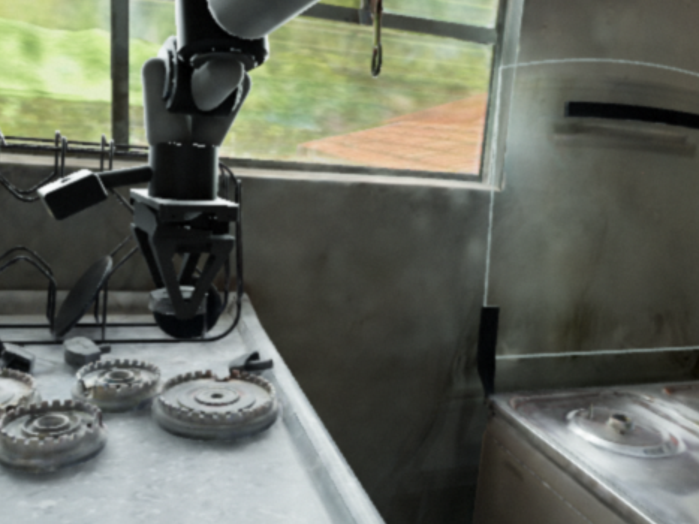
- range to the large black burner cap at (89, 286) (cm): 67.1
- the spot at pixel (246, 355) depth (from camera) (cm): 59.8
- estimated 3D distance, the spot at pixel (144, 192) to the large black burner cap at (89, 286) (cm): 14.9
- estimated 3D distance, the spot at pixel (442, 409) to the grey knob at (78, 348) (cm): 54.1
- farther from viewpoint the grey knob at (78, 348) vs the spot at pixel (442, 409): spot at pixel (442, 409)
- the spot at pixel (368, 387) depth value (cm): 91.8
